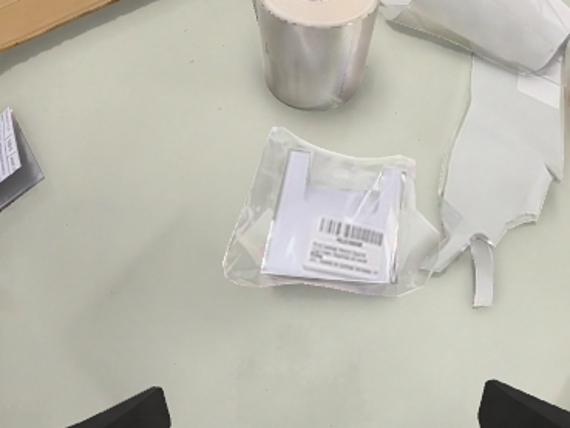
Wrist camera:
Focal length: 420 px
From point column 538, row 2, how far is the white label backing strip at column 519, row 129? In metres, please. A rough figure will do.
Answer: 0.10 metres.
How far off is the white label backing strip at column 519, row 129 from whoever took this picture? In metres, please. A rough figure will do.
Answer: 0.28 metres.
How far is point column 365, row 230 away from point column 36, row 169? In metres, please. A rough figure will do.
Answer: 0.24 metres.
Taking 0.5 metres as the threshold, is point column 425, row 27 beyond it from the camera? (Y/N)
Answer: N.
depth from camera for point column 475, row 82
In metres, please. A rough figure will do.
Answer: 0.29 metres.
